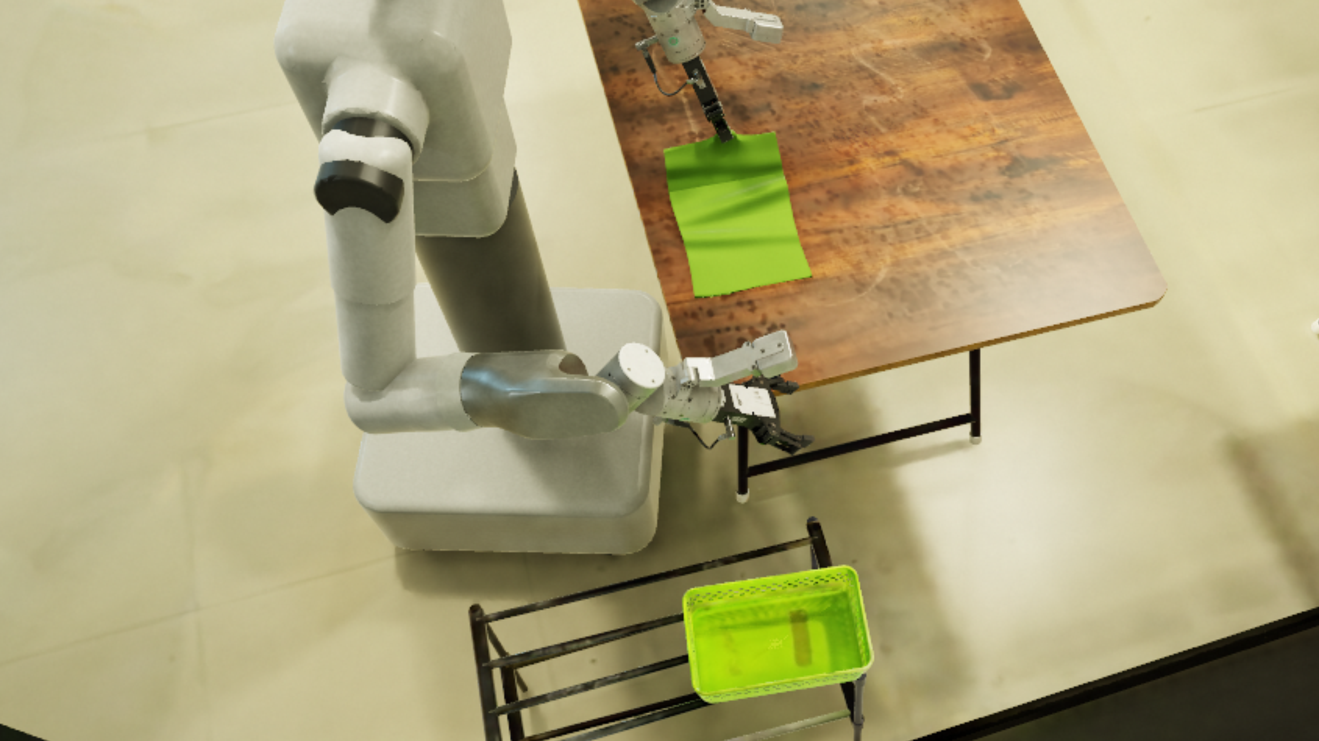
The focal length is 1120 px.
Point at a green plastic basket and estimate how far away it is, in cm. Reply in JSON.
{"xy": [770, 627], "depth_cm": 172.0}
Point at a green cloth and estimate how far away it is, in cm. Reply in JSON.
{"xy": [748, 203], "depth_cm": 166.0}
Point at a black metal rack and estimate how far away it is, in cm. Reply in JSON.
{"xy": [490, 718], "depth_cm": 164.8}
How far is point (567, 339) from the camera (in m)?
2.102
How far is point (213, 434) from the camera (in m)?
2.253
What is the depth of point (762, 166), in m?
1.678
